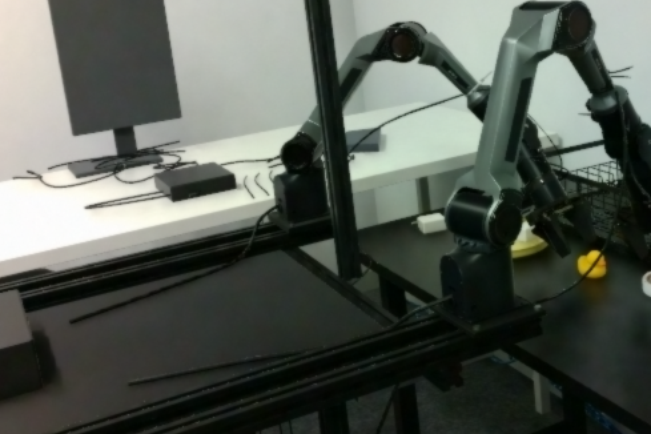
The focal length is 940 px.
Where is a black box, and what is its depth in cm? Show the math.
Position in the image: (184, 181)
Opposite edges: (158, 188), (234, 173)
Apparent size = sqrt((234 - 158)^2 + (188 - 173)^2) = 77 px
Physical size ≈ 17.3 cm
Depth = focal length * physical size / apparent size = 940 * 17.3 / 77 = 211.2 cm
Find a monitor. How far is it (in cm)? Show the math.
Position in the image: (96, 69)
Opposite edges: (58, 61), (170, 44)
Apparent size = sqrt((170 - 58)^2 + (61 - 44)^2) = 113 px
Physical size ≈ 26.9 cm
Depth = focal length * physical size / apparent size = 940 * 26.9 / 113 = 223.8 cm
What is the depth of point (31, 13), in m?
2.75
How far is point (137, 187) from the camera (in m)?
2.14
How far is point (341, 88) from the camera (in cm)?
168.0
